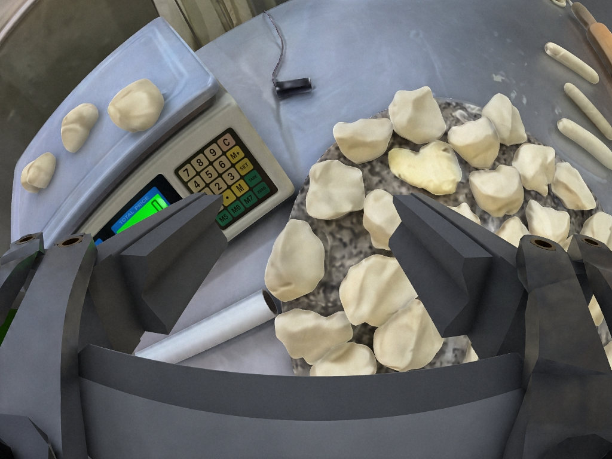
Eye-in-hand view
What distance is the white pipe at (218, 330) from the camera at, in mm?
Answer:
About 226 mm
How far is the point at (216, 54) from where the picture was taken, in mm?
Answer:
About 370 mm
Quick one: depth of the point at (113, 458), in mm?
Answer:
About 13 mm
what is distance between the point at (526, 104) and the white pipe at (218, 330)
In mm, please.
Answer:
About 444 mm
The point at (64, 181) from the point at (216, 54), distance, in mm?
Answer:
About 300 mm
The point at (64, 181) is it farther from camera than the point at (526, 104)?
Answer:
No
Depth of the point at (370, 218) from the viewer, in mm?
Answer:
About 207 mm
Tell me the distance from the viewpoint to the point at (140, 183). In mm, please.
Answer:
About 212 mm
